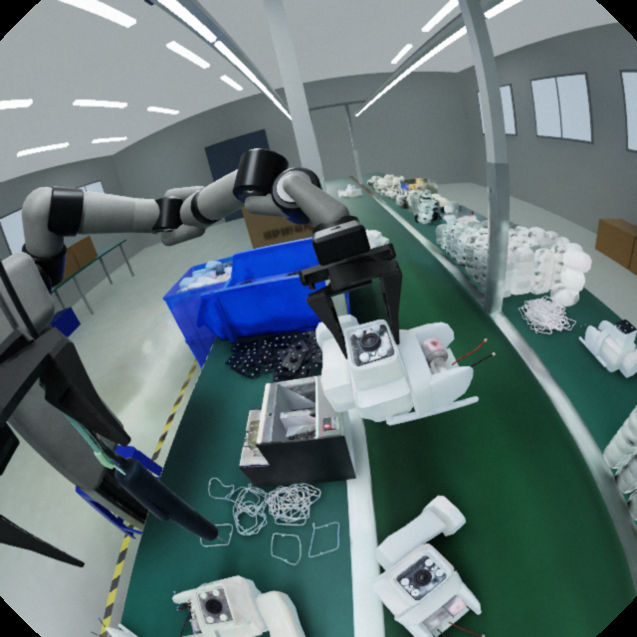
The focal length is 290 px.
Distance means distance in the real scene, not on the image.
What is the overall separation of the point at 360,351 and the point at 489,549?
0.376 meters

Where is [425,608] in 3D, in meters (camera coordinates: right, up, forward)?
(0.125, -0.338, 0.201)

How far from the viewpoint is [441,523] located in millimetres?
307

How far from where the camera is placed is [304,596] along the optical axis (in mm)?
287

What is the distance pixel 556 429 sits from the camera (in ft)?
1.328

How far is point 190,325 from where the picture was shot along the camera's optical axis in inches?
66.16

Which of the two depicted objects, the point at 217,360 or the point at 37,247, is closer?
the point at 37,247

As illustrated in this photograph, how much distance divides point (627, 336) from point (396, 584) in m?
0.684

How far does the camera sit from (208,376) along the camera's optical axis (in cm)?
76.8

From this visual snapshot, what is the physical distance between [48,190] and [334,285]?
1.611 feet

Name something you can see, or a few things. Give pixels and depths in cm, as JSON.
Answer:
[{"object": "black cylinder", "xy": [146, 493], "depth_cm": 23.1}, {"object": "grey box", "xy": [276, 450], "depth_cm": 39.1}]

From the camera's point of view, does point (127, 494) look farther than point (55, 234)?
Yes

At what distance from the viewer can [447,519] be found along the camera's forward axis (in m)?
0.306

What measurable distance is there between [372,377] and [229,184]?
299mm

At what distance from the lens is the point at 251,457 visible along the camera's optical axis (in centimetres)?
43.9

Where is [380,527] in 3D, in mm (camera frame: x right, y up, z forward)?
(98, -327, 368)

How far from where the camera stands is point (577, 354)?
1.727 ft

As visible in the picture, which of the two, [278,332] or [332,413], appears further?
[278,332]
